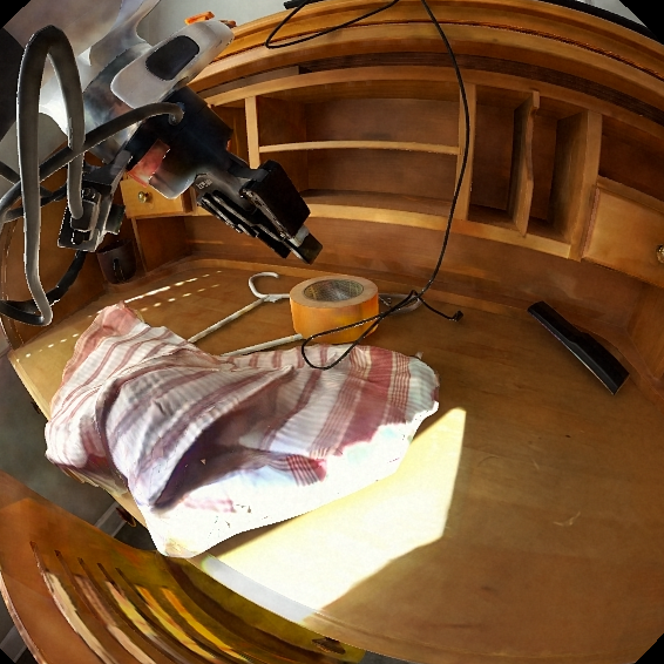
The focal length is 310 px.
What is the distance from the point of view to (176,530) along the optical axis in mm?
155

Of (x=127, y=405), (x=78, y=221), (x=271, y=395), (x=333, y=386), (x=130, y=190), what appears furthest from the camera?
(x=130, y=190)

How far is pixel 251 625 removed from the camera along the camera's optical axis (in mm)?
253

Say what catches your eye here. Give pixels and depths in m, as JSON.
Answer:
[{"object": "dark container", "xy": [123, 268], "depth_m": 0.550}, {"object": "black cable", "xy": [306, 1], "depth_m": 0.143}, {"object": "clothes hanger", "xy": [277, 298], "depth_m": 0.487}, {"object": "desk drawer", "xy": [627, 242], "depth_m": 0.217}]

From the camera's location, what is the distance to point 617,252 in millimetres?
229

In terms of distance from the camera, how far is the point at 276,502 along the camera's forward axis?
0.196m

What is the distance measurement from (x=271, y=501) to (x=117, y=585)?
25.8cm

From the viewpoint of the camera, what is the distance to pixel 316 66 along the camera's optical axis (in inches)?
12.92

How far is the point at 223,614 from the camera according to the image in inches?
10.36

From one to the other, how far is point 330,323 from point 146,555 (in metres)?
0.499

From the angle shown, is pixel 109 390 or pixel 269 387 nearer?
pixel 109 390

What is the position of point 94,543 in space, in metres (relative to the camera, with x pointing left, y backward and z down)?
(0.307, -0.247, 0.273)

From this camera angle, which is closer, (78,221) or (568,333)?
(78,221)

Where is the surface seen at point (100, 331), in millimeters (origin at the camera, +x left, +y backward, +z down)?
(301, -323, -3)

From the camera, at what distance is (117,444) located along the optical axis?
16.8cm

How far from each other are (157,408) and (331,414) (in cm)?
13.1

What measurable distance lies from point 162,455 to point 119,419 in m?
0.044

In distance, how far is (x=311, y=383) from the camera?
0.280m
